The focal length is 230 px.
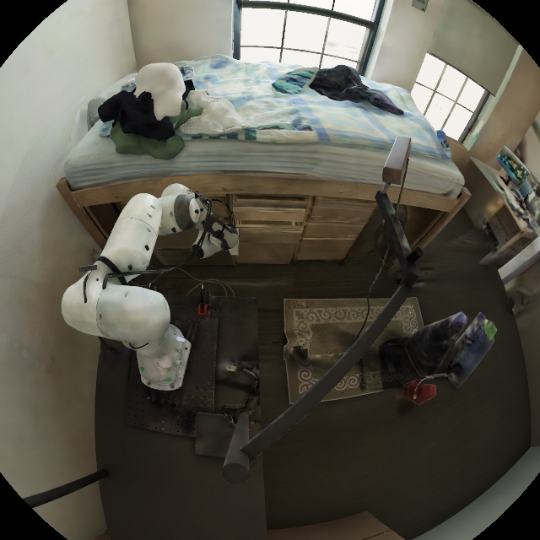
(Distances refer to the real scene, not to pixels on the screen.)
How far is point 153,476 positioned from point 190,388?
0.366m

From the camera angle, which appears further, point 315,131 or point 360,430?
point 360,430

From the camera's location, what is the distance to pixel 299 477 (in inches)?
39.90

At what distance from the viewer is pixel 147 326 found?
347 millimetres

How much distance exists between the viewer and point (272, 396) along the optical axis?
128.0 cm

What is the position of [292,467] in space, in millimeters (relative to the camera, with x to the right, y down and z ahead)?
(136, 1203, 1049)

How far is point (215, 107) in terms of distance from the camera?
68.9cm

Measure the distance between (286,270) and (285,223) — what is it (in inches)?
16.58

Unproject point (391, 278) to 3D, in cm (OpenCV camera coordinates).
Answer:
(101.6, 7.4, 177.0)

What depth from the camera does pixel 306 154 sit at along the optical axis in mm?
792

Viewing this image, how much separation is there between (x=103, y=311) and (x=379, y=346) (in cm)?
163.4

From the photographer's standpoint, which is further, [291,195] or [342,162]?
[291,195]

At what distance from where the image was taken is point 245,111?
809mm

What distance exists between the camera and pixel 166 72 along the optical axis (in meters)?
0.535

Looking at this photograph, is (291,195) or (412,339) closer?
(291,195)

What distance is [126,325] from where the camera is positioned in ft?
1.105

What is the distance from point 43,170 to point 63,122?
300 millimetres
